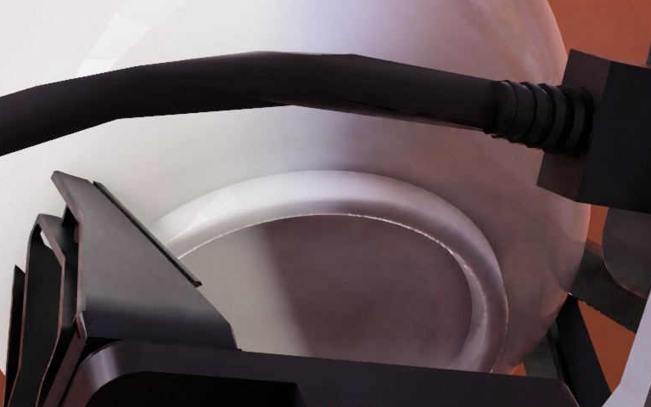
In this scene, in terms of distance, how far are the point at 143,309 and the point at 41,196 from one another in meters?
0.067

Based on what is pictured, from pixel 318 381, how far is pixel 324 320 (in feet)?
0.259

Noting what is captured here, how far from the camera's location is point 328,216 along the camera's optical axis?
0.977 ft

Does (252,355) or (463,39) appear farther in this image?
(463,39)

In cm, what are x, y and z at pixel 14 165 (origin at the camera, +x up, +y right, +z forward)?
(0.6, -4.8, 29.9)

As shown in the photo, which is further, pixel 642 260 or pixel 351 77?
pixel 642 260

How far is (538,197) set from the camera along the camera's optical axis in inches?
12.23

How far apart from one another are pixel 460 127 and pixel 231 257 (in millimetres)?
96

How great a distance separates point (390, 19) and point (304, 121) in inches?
0.82

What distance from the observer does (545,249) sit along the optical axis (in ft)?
1.043

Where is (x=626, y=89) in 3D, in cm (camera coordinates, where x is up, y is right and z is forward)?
(1.3, 3.3, 21.4)

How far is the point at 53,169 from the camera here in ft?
0.968

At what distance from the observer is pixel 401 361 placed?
32.5cm

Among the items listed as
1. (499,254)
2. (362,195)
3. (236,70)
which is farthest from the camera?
(499,254)

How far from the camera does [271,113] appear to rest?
28.8cm

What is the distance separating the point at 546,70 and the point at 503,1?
13 millimetres

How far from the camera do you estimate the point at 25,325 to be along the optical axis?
29.1 cm

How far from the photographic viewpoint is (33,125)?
0.184 metres

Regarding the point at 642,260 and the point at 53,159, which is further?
the point at 53,159

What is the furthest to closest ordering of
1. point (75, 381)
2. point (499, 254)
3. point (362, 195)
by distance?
1. point (499, 254)
2. point (362, 195)
3. point (75, 381)

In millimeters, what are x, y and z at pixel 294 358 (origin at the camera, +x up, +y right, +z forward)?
(-19, -4, 238)

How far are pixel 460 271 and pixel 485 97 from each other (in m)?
0.104

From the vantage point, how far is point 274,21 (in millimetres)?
290
